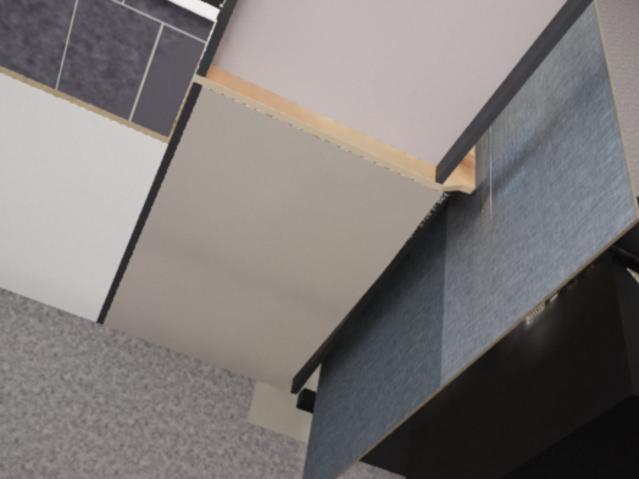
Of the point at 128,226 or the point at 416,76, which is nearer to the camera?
the point at 416,76

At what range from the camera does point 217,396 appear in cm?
137.5

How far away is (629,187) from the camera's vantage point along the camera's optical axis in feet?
2.416

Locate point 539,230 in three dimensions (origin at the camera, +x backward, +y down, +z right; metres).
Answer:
(-0.870, -0.010, 0.250)

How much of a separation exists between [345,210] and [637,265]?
1.387 feet

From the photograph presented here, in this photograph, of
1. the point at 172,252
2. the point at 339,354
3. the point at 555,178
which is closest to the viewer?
the point at 555,178

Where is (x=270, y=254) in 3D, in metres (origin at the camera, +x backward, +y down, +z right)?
(-1.163, 0.022, -0.075)

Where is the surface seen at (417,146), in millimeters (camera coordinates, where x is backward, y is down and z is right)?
(-1011, -122, 129)

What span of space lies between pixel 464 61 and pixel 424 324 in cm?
37.1

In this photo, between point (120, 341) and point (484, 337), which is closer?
point (484, 337)

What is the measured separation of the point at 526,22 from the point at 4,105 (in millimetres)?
672

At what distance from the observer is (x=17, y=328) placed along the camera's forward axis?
1295 millimetres

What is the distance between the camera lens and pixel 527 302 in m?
0.833

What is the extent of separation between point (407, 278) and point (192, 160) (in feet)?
1.287

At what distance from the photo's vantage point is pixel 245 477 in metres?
1.307

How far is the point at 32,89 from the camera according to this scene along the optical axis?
0.994 metres

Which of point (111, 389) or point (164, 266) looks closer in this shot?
point (164, 266)

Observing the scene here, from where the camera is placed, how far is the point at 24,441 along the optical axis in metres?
1.191

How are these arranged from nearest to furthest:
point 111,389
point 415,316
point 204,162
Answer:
point 204,162 → point 415,316 → point 111,389

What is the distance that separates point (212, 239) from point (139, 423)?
0.361m

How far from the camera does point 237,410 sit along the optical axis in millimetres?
1375

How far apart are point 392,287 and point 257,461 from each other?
15.23 inches

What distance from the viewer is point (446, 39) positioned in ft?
2.918
